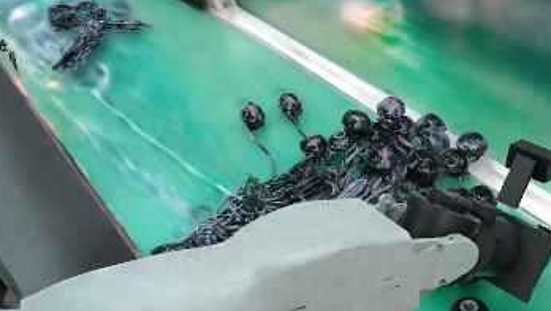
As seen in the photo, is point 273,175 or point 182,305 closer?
point 182,305

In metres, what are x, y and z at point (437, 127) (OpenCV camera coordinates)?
(0.217, -0.037, 0.954)

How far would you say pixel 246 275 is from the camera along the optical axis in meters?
0.503

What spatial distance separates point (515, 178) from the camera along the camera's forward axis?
0.659 meters

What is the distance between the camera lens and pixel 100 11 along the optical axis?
1502mm

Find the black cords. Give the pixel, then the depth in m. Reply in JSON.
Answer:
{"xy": [70, 53], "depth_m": 1.396}

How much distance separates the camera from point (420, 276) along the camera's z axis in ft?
1.764

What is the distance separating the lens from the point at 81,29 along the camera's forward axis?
1.383 metres

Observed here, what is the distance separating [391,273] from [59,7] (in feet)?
4.111

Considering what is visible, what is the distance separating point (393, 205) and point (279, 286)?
0.158m

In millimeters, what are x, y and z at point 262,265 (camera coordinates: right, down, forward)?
(-9, 78, 505)

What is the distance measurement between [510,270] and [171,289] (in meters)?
0.338

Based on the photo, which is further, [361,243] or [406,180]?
[406,180]

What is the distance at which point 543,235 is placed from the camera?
0.648 metres

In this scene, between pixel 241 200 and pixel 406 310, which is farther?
pixel 241 200

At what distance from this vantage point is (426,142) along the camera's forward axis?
0.947 m

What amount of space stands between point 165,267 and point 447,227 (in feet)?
0.719

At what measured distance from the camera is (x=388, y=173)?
92.1 cm
